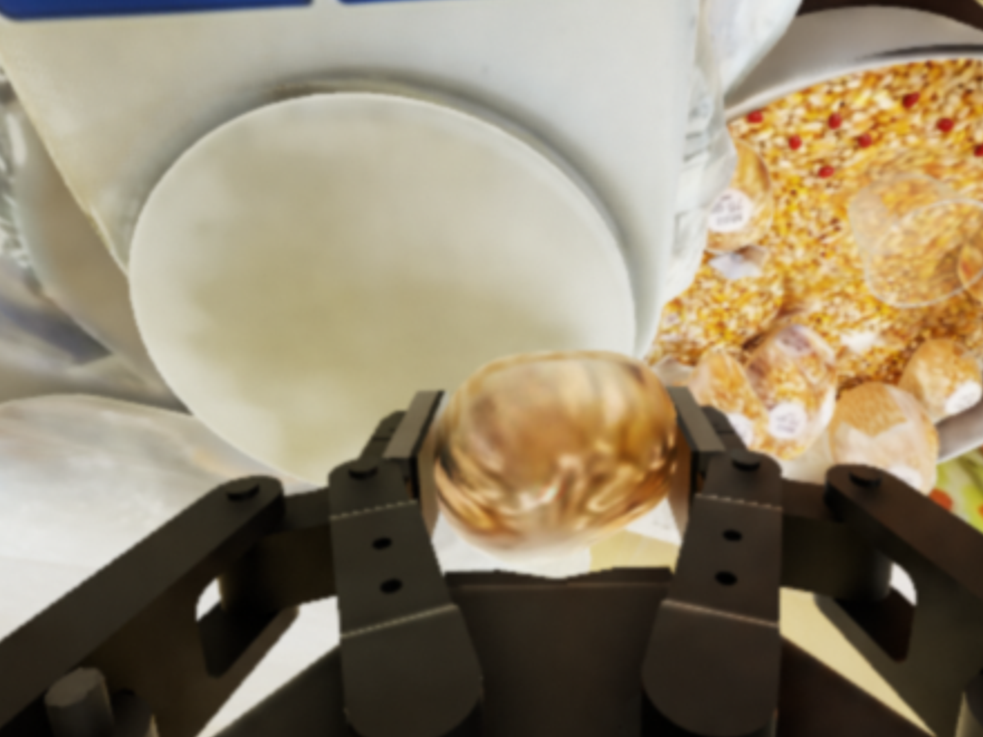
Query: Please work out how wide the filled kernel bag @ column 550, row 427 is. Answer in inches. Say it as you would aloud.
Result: two inches
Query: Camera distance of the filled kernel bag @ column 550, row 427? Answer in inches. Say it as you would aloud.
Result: five inches
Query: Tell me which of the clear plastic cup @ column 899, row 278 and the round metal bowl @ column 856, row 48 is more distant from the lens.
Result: the clear plastic cup
